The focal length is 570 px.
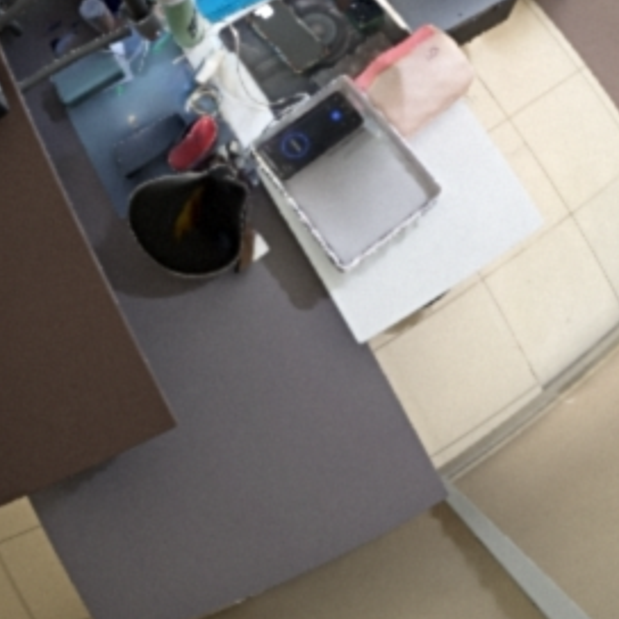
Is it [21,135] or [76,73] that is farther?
[76,73]

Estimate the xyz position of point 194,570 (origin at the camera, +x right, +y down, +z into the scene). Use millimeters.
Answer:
(-187, 482, 953)

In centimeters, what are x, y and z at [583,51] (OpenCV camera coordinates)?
(112.0, -93.6, 188.7)

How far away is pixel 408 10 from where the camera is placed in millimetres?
1471

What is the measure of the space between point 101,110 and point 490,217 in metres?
0.775

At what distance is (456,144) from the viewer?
1002mm

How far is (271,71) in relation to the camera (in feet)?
3.322

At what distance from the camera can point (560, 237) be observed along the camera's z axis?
72.48 inches

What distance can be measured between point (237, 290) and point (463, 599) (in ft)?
2.443

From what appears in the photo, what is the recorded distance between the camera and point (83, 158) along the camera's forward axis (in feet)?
3.308

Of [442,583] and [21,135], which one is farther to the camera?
[442,583]

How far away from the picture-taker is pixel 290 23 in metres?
1.009

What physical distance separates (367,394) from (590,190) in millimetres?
1382

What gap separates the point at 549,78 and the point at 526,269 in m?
0.724

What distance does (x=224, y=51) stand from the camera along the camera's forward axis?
1019 millimetres

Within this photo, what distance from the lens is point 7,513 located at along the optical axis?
1.782m

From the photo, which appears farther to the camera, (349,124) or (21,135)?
(349,124)
